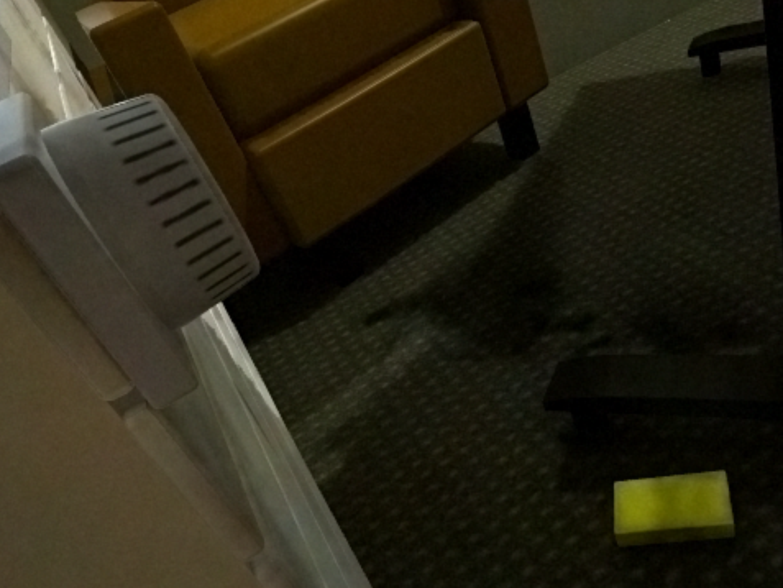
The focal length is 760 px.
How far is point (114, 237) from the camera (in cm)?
19.2
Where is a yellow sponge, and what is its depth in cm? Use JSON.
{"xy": [678, 511], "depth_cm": 75.0}
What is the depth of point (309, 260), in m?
1.470
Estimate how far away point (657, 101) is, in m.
1.562
